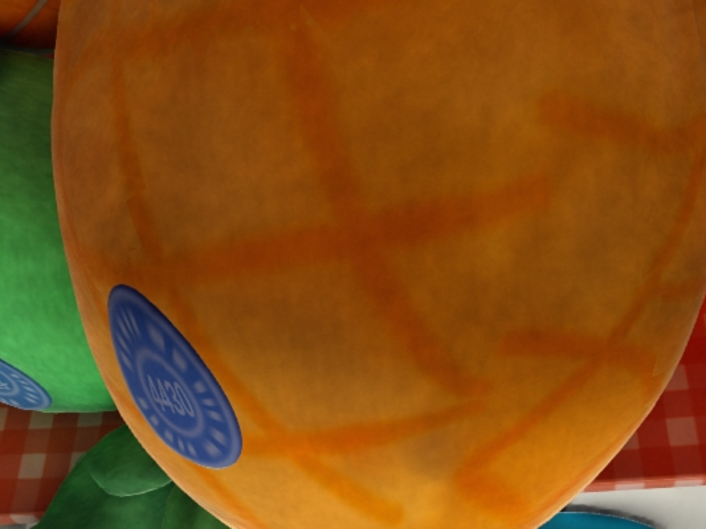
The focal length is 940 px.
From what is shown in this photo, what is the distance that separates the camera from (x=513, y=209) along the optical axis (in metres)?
0.075

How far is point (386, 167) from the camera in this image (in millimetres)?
73

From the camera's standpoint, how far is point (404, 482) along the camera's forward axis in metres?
0.088

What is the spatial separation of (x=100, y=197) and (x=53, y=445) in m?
0.119

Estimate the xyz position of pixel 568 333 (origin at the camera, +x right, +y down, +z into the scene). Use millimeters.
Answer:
(19, 6, 81)

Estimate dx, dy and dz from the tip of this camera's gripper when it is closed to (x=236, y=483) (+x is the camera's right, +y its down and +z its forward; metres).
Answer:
(-0.015, 0.019, -0.008)

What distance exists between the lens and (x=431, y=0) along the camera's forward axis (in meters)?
0.074

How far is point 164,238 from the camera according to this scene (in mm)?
80

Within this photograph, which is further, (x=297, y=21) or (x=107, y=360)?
(x=107, y=360)

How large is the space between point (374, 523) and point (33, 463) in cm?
11.9

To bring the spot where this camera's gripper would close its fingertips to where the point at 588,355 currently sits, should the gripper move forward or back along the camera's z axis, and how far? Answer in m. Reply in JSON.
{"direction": "back", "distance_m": 0.020}

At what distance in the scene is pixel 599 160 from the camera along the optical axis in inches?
3.05

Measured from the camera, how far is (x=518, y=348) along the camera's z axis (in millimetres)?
79

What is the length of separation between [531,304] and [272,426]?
1.03 inches

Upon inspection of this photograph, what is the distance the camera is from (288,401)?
8.2 cm

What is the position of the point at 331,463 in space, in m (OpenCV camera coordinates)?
(-0.002, 0.018, 0.086)

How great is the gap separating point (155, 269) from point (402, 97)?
1.05 inches

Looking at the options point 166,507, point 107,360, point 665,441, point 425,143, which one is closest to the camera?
point 425,143

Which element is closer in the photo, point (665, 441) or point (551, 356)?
point (551, 356)

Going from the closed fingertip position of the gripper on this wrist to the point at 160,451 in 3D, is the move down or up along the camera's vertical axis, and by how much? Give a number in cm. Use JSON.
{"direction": "down", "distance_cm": 1.8}

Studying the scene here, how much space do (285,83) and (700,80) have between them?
39 mm

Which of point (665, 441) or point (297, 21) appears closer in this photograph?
point (297, 21)

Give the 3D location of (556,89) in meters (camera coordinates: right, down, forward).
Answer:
(0.016, -0.014, 0.074)

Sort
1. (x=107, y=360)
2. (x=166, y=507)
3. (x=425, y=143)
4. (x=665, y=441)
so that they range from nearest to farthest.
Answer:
1. (x=425, y=143)
2. (x=107, y=360)
3. (x=166, y=507)
4. (x=665, y=441)

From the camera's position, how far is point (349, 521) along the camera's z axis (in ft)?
0.306

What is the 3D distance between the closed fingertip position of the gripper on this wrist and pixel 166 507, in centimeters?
6.4
